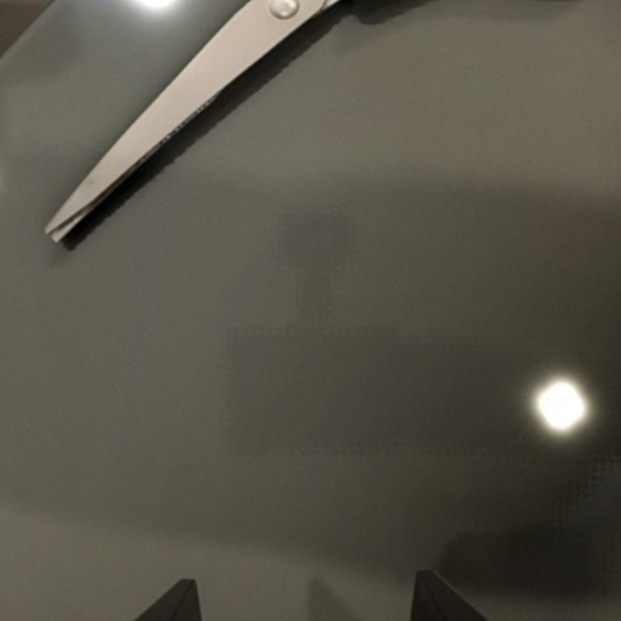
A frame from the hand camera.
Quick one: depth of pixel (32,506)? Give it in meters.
~0.174 meters

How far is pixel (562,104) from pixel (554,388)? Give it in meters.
~0.087 meters

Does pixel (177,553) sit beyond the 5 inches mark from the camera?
yep

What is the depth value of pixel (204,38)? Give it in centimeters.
~15.7 centimeters

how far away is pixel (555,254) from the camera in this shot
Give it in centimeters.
~16.3 centimeters

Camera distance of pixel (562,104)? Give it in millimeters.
~158 millimeters

